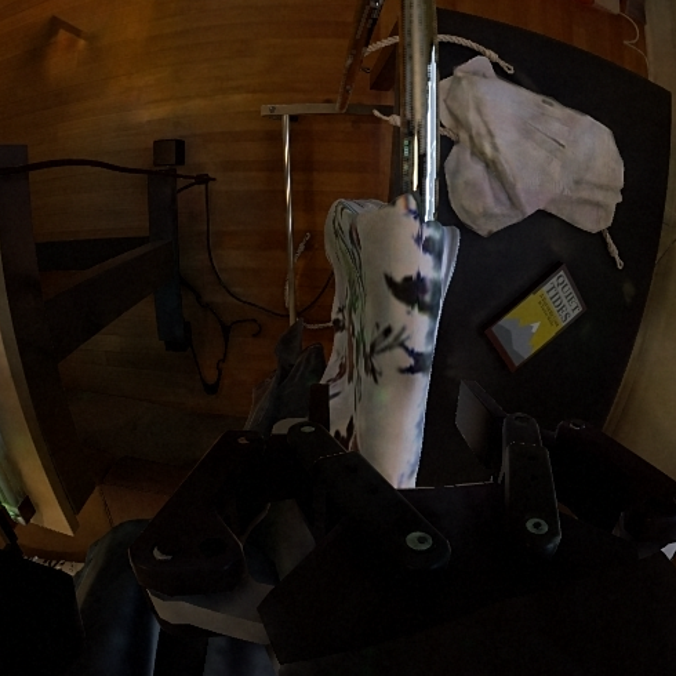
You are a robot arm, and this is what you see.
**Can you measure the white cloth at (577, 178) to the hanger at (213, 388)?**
110.2 cm

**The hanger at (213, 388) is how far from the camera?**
118.1 cm

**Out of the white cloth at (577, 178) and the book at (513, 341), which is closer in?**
The white cloth

